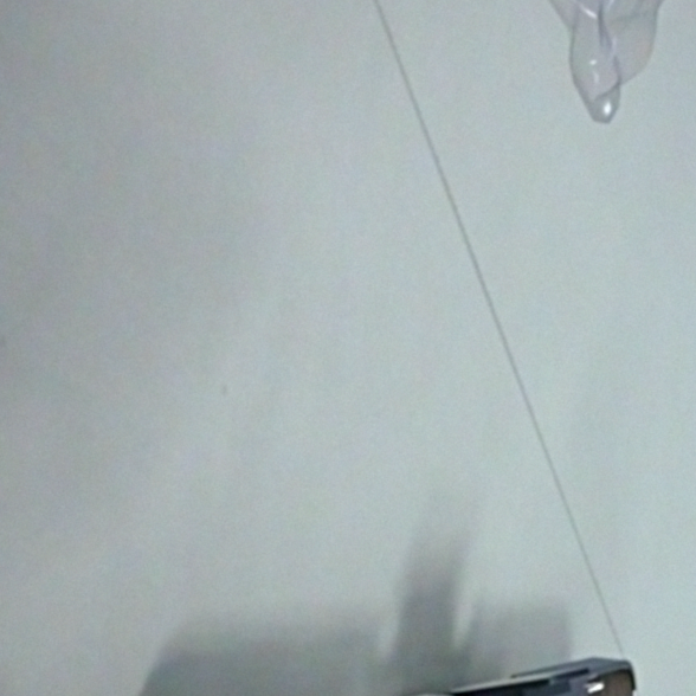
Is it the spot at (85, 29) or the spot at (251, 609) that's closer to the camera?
the spot at (85, 29)
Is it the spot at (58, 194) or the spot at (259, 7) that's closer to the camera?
the spot at (58, 194)
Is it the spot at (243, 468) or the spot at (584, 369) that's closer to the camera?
the spot at (243, 468)
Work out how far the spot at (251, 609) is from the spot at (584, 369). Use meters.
0.190 m
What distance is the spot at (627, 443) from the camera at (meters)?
0.421 m
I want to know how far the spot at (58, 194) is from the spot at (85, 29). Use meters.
0.023 m
